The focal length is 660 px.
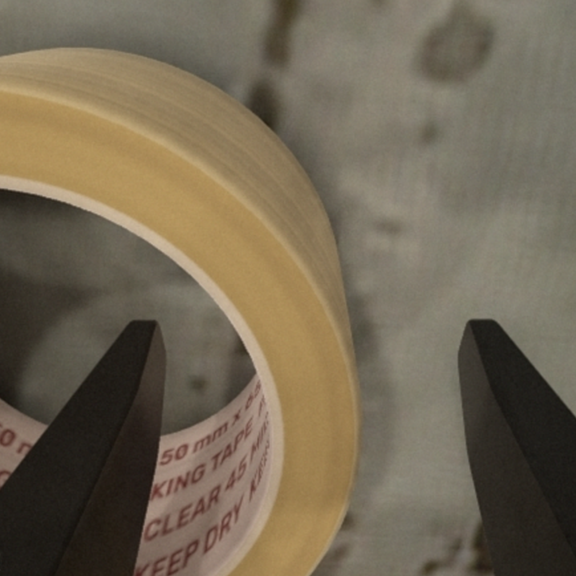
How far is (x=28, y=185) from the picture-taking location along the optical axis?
0.256 ft

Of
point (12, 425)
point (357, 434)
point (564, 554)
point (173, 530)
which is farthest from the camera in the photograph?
point (12, 425)

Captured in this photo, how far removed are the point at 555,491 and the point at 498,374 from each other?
0.060ft

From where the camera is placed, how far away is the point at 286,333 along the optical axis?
0.281 ft

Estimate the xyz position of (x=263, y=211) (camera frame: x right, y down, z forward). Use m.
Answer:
(-0.003, -0.009, 0.080)

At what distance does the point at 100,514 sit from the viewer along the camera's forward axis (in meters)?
0.079

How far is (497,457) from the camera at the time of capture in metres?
0.088

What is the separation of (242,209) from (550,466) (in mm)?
47

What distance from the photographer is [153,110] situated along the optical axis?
3.25 inches

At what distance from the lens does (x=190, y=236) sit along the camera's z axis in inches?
3.16

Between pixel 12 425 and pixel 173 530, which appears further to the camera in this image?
pixel 12 425

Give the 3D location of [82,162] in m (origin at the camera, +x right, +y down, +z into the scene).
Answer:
(-0.024, -0.015, 0.077)

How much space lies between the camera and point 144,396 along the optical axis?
0.299 ft

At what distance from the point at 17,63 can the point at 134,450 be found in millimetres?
54

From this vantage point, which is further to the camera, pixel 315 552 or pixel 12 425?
pixel 12 425

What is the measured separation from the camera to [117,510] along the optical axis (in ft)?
0.278

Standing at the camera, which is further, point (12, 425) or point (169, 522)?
point (12, 425)

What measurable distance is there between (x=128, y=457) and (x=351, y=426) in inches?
1.17

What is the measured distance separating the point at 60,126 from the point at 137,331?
3.3 centimetres

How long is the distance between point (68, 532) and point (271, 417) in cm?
3.0

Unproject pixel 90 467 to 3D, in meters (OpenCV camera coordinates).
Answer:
(-0.023, 0.021, 0.077)

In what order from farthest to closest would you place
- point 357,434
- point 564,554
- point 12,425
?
point 12,425, point 357,434, point 564,554

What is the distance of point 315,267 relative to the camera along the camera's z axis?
3.32 inches
